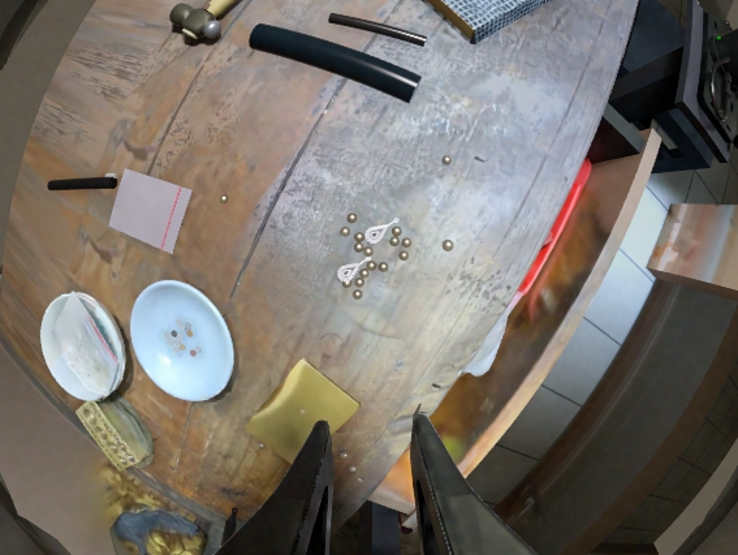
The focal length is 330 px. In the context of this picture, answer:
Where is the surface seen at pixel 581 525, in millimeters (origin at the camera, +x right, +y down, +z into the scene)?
(702, 816, 713)

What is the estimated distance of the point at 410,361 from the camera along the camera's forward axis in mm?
229

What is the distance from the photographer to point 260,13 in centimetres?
18.8

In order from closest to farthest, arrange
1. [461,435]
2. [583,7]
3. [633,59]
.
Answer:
[583,7]
[461,435]
[633,59]

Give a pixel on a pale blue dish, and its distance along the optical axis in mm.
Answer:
[158,318], 217 mm

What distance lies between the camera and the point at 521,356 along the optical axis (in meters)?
0.305

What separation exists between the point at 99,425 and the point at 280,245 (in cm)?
26.7

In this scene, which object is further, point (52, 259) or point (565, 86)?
point (52, 259)

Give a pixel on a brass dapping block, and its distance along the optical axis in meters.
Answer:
[99,421], 0.227 meters

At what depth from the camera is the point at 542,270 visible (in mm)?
349

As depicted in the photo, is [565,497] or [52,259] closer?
[52,259]

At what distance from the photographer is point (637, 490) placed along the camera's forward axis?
2.160ft

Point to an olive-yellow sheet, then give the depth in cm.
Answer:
(320, 401), 23.2 cm

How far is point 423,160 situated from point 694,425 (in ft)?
4.033

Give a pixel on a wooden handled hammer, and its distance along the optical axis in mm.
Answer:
(184,17), 172 mm

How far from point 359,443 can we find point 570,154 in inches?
10.88

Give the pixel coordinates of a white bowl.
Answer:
[65,377]

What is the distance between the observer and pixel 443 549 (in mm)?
47

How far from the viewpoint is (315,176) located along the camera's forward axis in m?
0.210

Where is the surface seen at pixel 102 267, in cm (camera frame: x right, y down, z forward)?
(-23.3, -1.0, 22.4)

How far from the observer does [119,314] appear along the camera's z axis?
230mm

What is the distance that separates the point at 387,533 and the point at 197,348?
0.436 m
